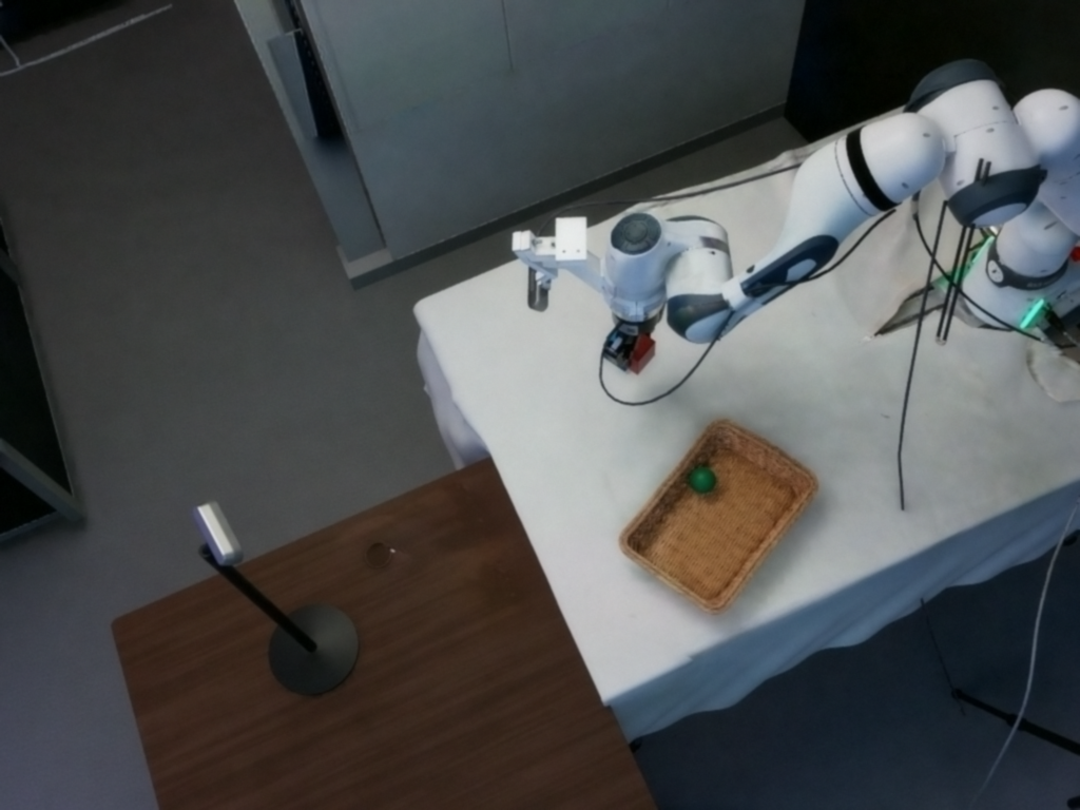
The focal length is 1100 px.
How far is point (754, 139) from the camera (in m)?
3.09
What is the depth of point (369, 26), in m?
2.24
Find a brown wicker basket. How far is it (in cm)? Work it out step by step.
Position in the image: (671, 546)
Endpoints: (664, 584), (771, 444)
Size in the image = sqrt((771 - 664)**2 + (584 - 444)**2) = 176 px
Physical size ~ 29.7 cm
Depth = focal length * physical size / size in the image = 1100 * 29.7 / 176 = 185.6 cm
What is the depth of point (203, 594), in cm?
186.9
